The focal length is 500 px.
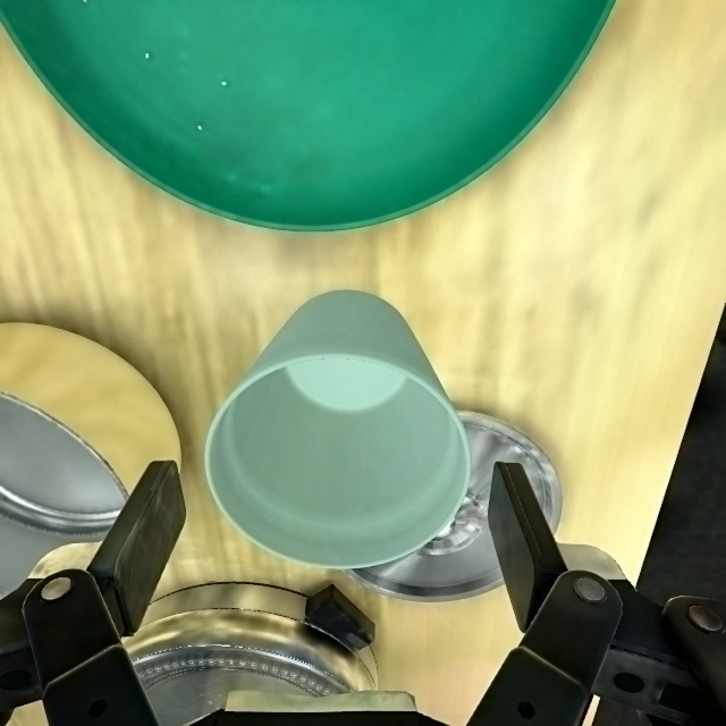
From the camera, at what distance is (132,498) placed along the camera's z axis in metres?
0.119

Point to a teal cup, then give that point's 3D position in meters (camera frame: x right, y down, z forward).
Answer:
(378, 489), at (0.006, 0.046, 0.182)

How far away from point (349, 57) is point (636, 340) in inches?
6.18

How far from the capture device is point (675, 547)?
126.0 centimetres

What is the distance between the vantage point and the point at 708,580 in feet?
4.296

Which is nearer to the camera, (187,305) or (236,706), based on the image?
(236,706)

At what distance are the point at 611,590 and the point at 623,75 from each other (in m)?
0.163

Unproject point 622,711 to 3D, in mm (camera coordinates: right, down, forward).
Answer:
(803, 1080, 1562)

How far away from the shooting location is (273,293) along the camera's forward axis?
204 mm

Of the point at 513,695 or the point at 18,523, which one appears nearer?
the point at 513,695

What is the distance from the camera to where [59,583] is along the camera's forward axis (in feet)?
0.309

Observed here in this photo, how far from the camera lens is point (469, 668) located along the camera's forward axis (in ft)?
1.010

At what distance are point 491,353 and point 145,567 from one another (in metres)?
0.153

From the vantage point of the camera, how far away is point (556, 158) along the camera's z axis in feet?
0.593

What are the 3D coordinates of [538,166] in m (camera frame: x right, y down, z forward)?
(0.063, -0.071, 0.182)

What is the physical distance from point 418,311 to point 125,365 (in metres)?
0.122

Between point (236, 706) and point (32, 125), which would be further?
point (32, 125)

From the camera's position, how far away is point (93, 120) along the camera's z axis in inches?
6.24
